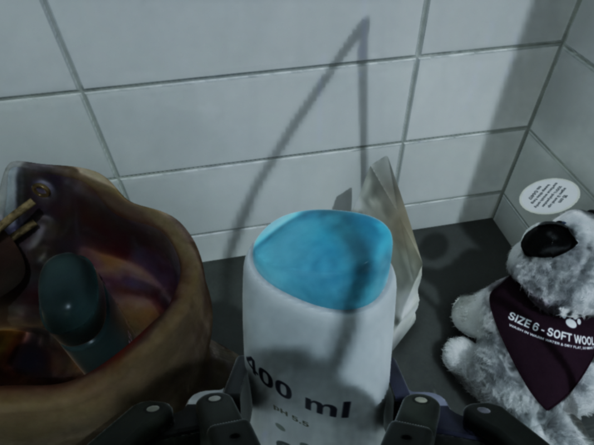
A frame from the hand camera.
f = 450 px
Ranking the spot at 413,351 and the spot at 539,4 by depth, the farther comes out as the spot at 413,351.
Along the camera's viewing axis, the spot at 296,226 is 5 inches out.
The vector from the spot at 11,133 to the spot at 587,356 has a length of 16 inches.
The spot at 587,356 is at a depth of 11 inches.
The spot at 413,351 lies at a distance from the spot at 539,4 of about 11 inches.
